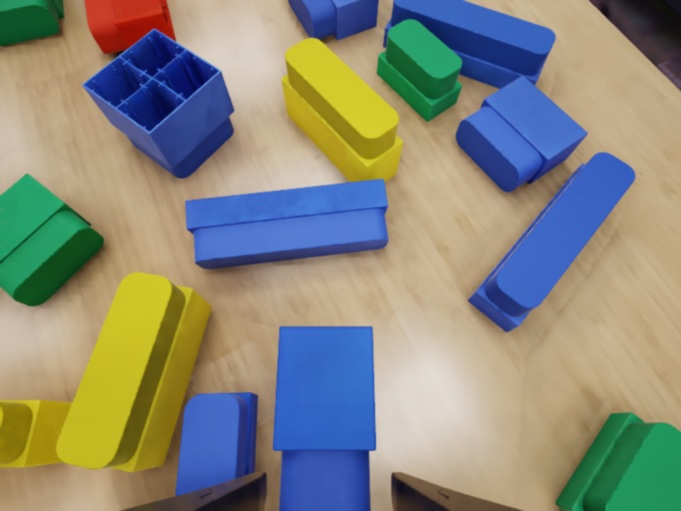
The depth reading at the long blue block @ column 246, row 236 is 0.261 meters.
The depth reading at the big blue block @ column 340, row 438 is 0.128 meters.
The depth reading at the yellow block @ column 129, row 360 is 0.203 meters.
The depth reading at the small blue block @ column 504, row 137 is 0.286 meters.
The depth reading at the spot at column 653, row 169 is 0.312 meters.
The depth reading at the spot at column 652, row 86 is 0.341 meters.
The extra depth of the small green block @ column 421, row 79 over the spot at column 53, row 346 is 0.041 meters.
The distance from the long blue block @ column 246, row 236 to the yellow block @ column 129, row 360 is 0.096 meters.
